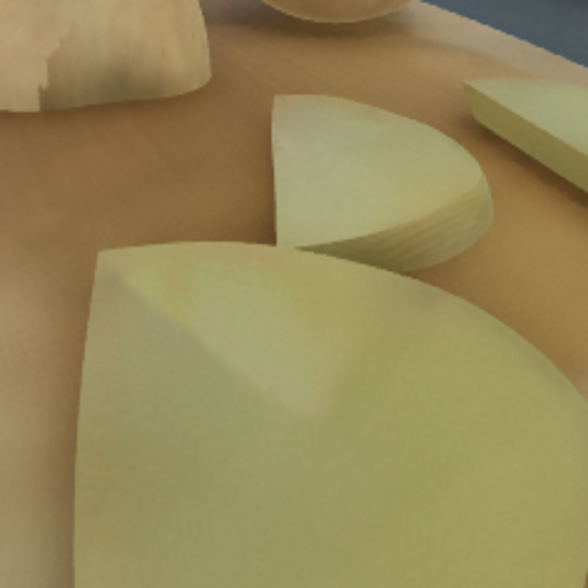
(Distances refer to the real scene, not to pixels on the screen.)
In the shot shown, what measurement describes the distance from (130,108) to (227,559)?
3.19 inches

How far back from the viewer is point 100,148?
0.277 feet

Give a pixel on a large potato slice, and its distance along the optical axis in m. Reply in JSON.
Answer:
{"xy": [335, 479], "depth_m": 0.038}

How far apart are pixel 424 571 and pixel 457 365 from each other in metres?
0.018

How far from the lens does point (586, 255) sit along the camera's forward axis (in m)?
0.071

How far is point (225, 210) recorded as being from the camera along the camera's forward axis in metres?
0.073

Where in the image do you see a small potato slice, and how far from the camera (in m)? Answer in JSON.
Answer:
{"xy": [340, 203], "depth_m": 0.068}

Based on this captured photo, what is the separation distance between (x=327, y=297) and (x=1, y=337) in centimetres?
3.0

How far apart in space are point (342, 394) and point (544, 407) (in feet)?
0.049

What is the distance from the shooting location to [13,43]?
0.088 meters

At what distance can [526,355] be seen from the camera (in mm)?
47

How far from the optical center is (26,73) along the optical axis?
3.55 inches

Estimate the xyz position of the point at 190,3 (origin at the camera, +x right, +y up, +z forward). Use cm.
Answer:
(-1.9, 5.1, 10.2)

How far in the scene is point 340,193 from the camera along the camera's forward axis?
0.070 metres

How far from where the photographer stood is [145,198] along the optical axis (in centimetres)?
7.4

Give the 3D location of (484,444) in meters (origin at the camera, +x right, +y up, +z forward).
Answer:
(0.013, -0.010, 0.040)
